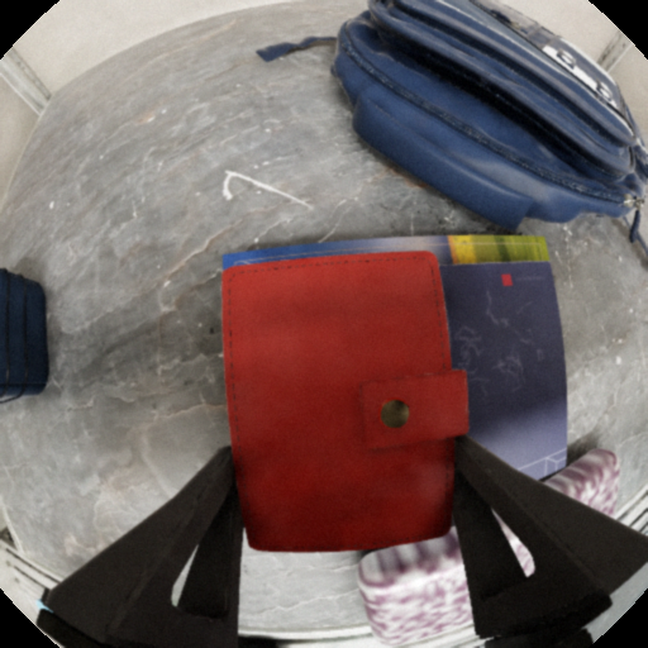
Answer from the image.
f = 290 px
How far is the red notebook at (334, 353) from where the picture was taken? ~9 cm
the depth at the spot at pixel (436, 72)? ~15 cm
is the spot at pixel (289, 452) closer than 20 cm to the camera Yes
Which is the more faraway one, the dark blue bag at (538, 143) or the spot at pixel (262, 115)? The spot at pixel (262, 115)
Give me the depth of the spot at pixel (327, 98). ~18 cm
